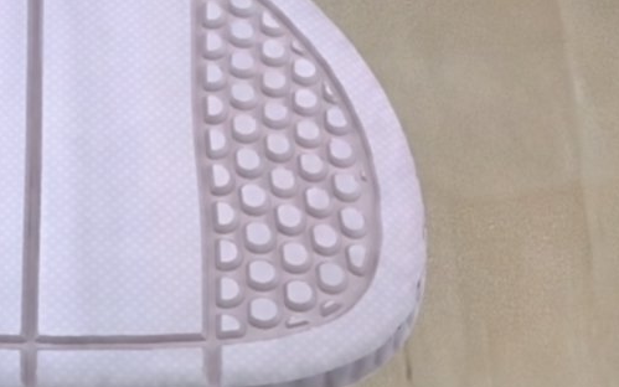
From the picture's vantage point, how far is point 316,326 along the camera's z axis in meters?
0.222

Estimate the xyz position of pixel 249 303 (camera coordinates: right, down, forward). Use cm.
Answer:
(-0.9, 1.8, 22.1)

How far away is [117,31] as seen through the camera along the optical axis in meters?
0.237

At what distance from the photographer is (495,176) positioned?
473mm

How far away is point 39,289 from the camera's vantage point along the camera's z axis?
0.214 metres

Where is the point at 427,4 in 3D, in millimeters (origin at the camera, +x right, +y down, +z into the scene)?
(42, -68, 496)

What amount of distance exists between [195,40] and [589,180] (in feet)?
0.864

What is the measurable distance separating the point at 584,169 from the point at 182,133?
0.273 metres

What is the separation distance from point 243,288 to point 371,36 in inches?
10.87

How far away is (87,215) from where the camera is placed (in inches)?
8.69

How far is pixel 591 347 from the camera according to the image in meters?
0.453

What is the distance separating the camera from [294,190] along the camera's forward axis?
0.765 ft

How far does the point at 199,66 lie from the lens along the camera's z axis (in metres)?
0.240

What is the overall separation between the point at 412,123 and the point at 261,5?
0.231 metres

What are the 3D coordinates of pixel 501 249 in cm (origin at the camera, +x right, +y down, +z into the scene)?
(6.4, 1.9, 46.2)

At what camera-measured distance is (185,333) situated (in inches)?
8.47
